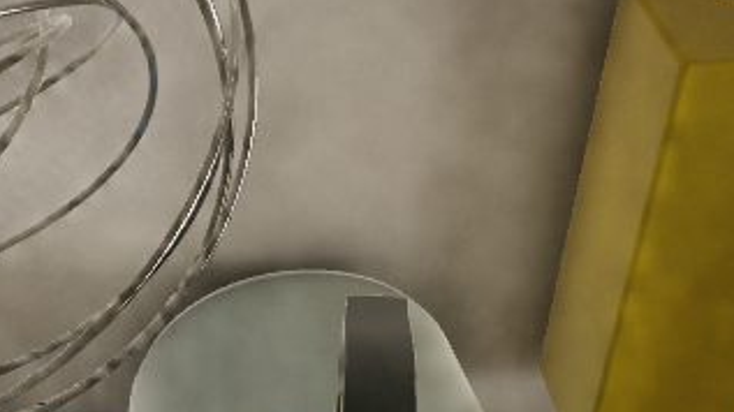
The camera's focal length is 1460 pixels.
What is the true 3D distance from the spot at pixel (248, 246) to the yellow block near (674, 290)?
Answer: 0.069 meters
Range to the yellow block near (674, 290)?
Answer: 0.225 meters
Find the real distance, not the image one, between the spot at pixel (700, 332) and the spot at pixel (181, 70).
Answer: 0.091 meters
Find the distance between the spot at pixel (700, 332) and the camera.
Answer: 0.232 meters
